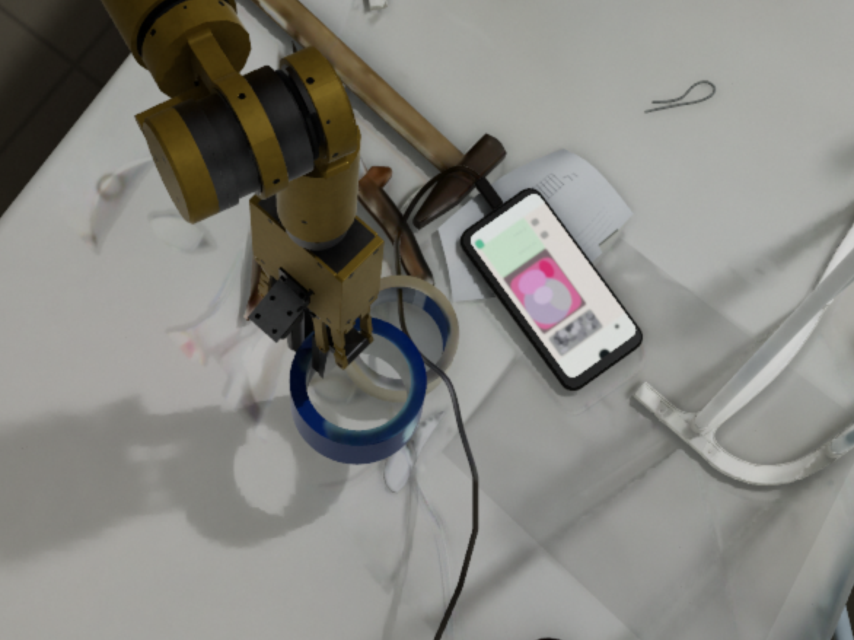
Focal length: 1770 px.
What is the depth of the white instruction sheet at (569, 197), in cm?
149.8
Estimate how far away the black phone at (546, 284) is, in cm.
148.1
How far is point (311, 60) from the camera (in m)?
0.96
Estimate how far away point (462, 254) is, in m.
1.49
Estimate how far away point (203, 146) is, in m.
0.94
